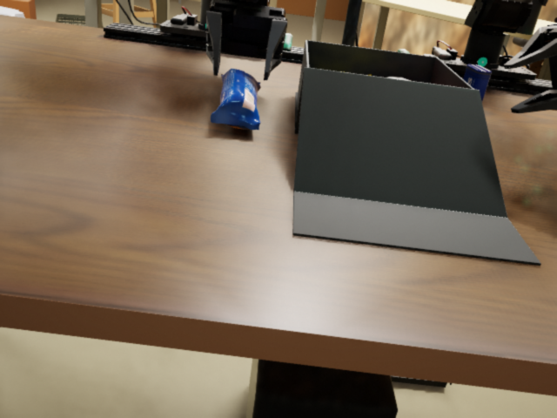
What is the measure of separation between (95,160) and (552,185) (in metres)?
0.485

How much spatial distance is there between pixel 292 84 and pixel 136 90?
0.831 ft

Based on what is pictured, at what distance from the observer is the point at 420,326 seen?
0.335 meters

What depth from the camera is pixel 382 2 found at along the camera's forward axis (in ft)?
7.842

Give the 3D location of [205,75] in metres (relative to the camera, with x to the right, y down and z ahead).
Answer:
(-0.113, -0.209, 0.817)

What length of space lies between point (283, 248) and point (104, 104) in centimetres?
35.8

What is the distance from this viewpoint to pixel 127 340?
0.327 metres

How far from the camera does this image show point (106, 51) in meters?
0.872

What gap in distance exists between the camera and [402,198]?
0.490 meters

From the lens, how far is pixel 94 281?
33.6cm

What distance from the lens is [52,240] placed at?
0.370 m

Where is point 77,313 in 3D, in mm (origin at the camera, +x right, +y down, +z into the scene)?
(-122, 63, 318)

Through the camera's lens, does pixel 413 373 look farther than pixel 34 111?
No

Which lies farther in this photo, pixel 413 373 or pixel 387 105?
pixel 387 105

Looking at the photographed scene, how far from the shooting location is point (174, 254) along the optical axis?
1.224 feet

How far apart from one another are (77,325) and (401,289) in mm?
216

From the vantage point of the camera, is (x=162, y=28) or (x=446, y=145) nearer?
(x=446, y=145)
